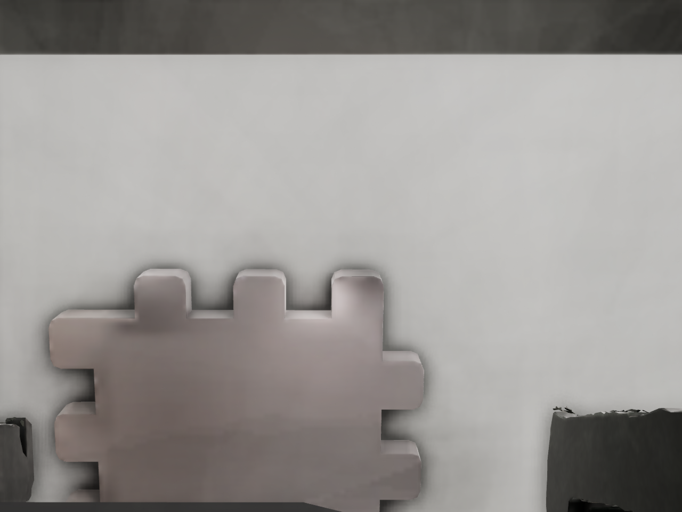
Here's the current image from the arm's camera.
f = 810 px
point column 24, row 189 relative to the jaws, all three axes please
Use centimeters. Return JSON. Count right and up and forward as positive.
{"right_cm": -3.7, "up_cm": 3.7, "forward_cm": 0.9}

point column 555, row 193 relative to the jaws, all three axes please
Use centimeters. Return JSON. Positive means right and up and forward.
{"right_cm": 3.8, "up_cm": 3.6, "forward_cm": 1.1}

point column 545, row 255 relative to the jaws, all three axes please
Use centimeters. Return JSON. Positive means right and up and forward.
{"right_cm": 3.7, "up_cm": 2.7, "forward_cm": 1.1}

